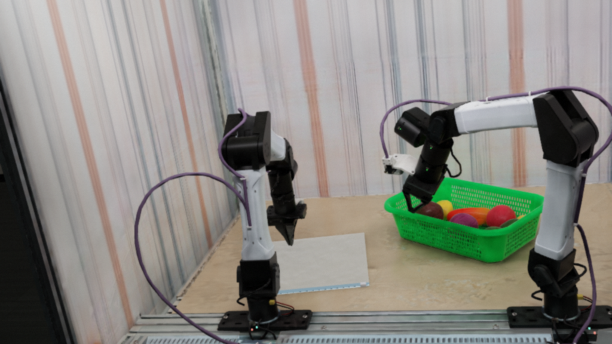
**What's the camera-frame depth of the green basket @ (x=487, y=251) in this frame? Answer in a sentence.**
In camera coordinates, the green basket @ (x=487, y=251) has a depth of 1.53 m.

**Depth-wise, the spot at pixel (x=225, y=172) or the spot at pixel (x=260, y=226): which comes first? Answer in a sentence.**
Of the spot at pixel (x=225, y=172) and the spot at pixel (x=260, y=226), the one in front from the camera's view is the spot at pixel (x=260, y=226).

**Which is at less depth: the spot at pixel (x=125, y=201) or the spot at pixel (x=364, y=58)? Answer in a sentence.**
Weighing the spot at pixel (x=125, y=201) against the spot at pixel (x=364, y=58) for camera distance, the nearer is the spot at pixel (x=125, y=201).

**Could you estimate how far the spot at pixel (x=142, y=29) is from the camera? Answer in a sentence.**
The spot at pixel (x=142, y=29) has a depth from the camera of 1.66 m.

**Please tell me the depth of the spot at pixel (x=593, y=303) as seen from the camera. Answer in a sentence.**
The camera sees the spot at pixel (x=593, y=303) at a depth of 1.23 m.

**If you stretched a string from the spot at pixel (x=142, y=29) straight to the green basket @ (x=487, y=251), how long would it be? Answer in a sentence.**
The straight-line distance between the spot at pixel (x=142, y=29) and the green basket @ (x=487, y=251) is 1.01 m.

